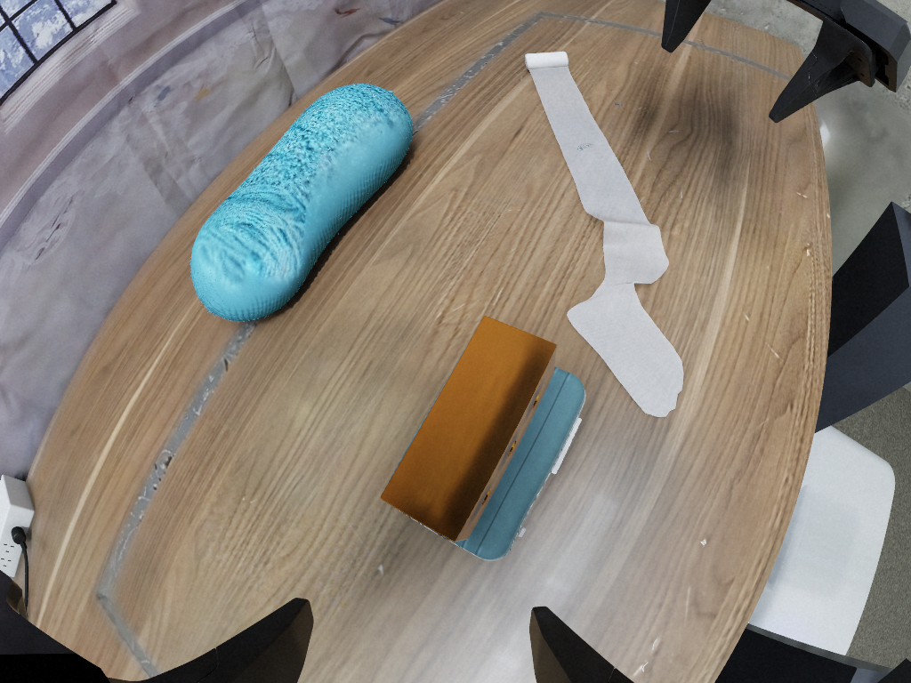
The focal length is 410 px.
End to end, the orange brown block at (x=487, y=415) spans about 10.3cm.
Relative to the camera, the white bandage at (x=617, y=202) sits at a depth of 32.5cm.
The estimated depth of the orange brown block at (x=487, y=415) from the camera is 18.4cm.
